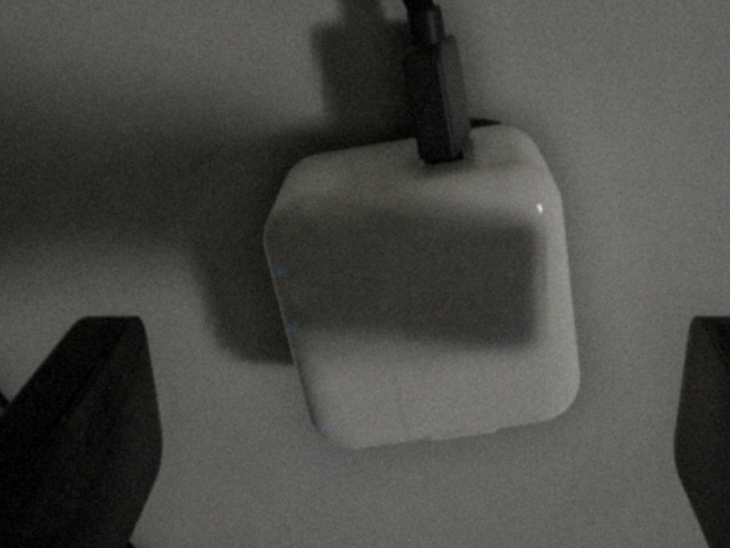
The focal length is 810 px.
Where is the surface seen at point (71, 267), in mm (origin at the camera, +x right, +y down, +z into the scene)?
(-53, -1, 153)

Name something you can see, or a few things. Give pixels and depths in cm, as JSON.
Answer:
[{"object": "white charger", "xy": [348, 240], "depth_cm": 11.8}]

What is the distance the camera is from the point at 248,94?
0.137m

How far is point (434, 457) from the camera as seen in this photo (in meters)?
0.168

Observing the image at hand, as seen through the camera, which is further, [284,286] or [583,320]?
[583,320]

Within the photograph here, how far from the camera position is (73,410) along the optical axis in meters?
0.080

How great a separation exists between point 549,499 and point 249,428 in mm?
64

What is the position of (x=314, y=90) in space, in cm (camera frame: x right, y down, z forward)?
(-0.8, -3.1, 13.6)

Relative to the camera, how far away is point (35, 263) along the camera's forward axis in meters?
0.153

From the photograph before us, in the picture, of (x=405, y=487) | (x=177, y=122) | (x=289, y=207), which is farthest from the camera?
(x=405, y=487)

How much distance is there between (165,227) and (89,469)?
0.072 meters

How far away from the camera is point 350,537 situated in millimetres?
178

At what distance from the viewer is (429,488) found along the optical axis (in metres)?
0.171

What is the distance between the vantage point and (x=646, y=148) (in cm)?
13.7

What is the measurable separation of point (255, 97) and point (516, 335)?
0.059 meters

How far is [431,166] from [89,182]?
6.3cm

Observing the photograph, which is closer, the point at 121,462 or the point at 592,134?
the point at 121,462

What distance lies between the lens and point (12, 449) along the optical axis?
74 mm
